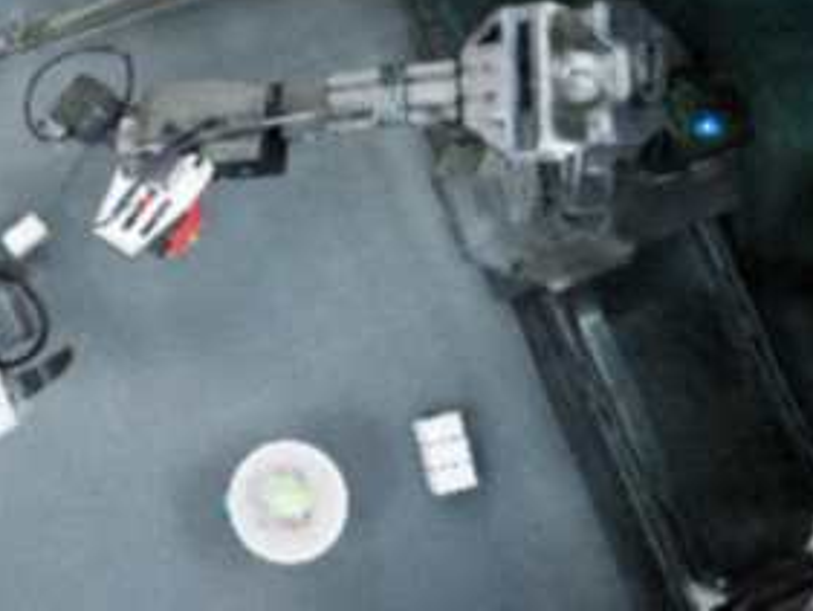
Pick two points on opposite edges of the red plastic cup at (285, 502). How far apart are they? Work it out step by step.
Actual span ~ 10.2 cm
Edge pixels: (228, 502), (347, 502)
Span in pixels = 347 - 228 = 119 px
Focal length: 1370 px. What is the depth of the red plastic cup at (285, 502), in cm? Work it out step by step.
Depth = focal length * actual span / span in pixels = 1370 * 10.2 / 119 = 117.4 cm
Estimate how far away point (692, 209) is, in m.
1.31
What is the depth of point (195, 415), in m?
1.28
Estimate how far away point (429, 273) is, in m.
1.31
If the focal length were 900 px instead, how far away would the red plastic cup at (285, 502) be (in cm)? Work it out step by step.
Depth = focal length * actual span / span in pixels = 900 * 10.2 / 119 = 77.1 cm
